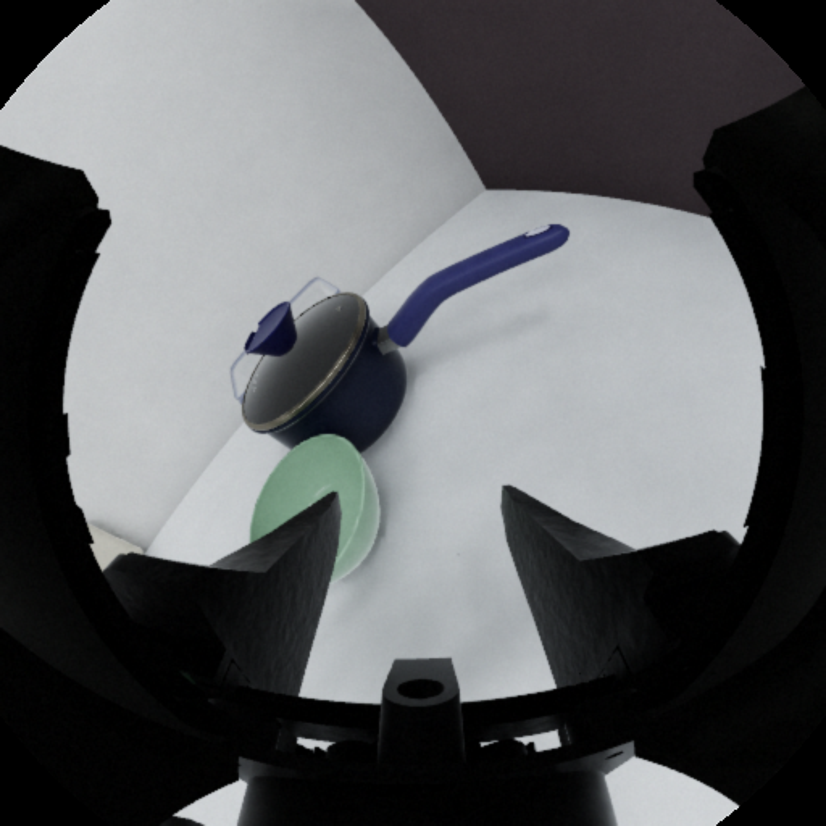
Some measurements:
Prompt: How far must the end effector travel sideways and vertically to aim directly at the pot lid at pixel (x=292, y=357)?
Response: Left by 109mm and up by 23mm.

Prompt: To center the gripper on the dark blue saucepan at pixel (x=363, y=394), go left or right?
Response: Left.

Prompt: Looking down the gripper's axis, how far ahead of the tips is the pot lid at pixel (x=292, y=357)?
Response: About 182mm.

